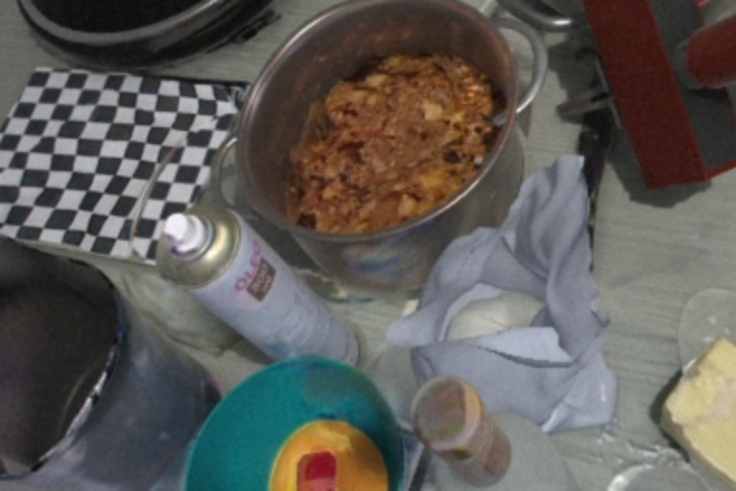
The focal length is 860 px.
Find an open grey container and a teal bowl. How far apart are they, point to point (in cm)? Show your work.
Open grey container: at (35, 376), depth ≈ 75.8 cm
Teal bowl: at (226, 478), depth ≈ 64.4 cm
Offset across the image ≈ 20.4 cm
Depth offset = 75.8 − 64.4 = 11.4 cm
Total distance = √(offset across the image² + depth offset²) = √(20.4² + 11.4²) = 23.4 cm
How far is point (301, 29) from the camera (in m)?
0.746
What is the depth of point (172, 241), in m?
0.531
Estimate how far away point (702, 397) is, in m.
0.610
